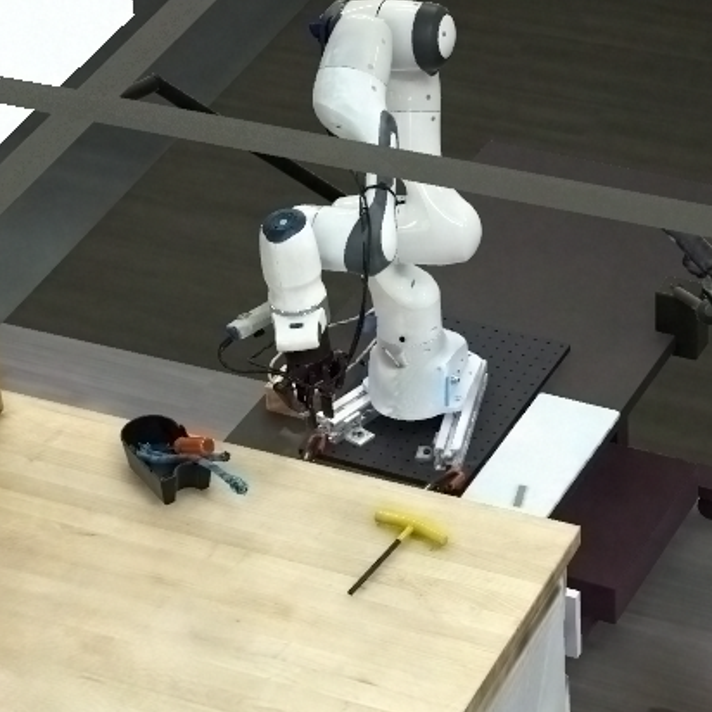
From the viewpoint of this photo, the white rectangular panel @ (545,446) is 15.3ft away.
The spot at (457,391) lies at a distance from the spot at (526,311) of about 1.2ft.
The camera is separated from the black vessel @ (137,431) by 14.8ft.
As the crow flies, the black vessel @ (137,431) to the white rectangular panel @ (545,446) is 2.3ft.
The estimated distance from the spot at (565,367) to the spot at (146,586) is 3.3ft.
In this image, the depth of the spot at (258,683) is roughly 13.2ft.
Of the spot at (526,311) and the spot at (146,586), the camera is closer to the spot at (146,586).
